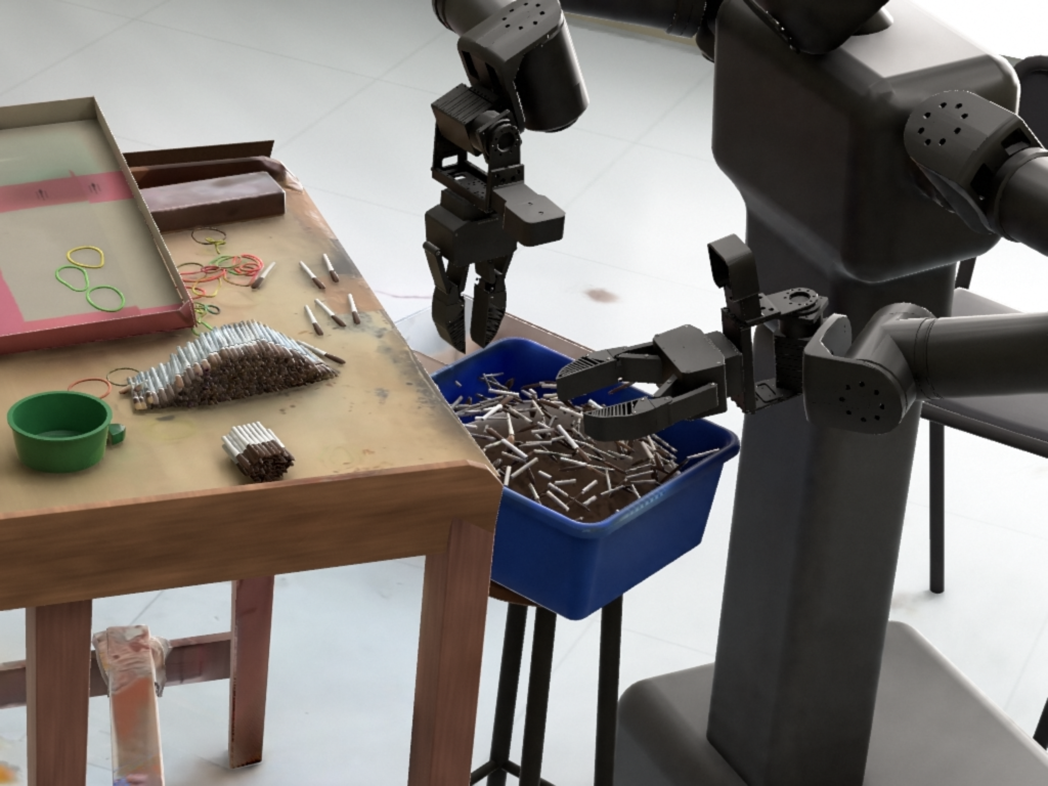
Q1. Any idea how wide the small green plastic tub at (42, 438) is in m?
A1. I'd estimate 0.10 m.

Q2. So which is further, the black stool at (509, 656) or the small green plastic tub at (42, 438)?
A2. The black stool is farther.

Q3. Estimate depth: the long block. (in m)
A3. Looks like 3.00 m.

